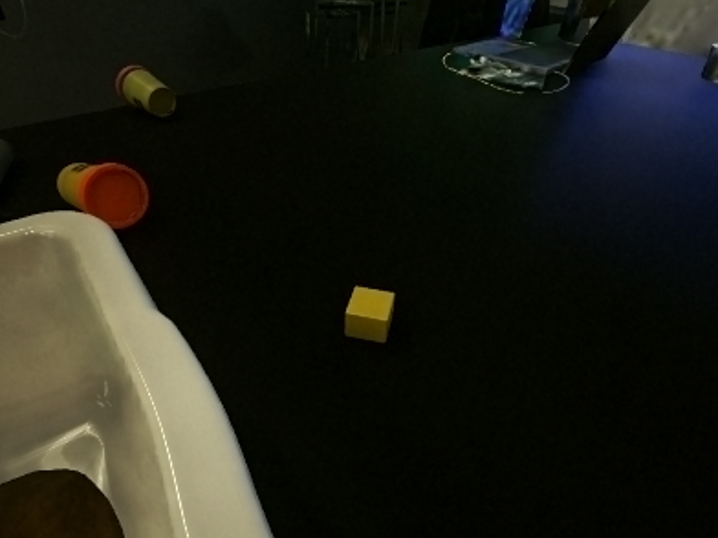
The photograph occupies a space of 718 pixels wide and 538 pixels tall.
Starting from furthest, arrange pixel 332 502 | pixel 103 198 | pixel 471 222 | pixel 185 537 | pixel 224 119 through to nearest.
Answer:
pixel 224 119 → pixel 471 222 → pixel 103 198 → pixel 332 502 → pixel 185 537

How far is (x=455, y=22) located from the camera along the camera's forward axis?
160.3 centimetres

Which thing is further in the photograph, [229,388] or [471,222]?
[471,222]

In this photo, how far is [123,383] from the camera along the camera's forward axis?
221 mm

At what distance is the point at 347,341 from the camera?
27.9 cm

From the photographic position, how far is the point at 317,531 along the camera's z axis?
0.187m

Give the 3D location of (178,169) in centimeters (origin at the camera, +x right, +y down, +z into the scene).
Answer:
(-18.8, -10.3, 46.3)

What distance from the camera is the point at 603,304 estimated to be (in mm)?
315

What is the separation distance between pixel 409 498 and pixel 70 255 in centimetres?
18.7

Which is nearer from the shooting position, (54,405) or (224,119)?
(54,405)

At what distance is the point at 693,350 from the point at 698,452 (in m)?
0.087

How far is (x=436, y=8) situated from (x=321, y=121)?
1335mm

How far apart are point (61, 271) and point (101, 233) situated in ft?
0.109

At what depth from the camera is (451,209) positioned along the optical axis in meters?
0.420

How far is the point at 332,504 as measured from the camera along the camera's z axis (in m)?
0.197

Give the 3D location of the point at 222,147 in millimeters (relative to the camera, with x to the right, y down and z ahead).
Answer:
(-157, -139, 512)

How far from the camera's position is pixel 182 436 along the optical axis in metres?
0.109
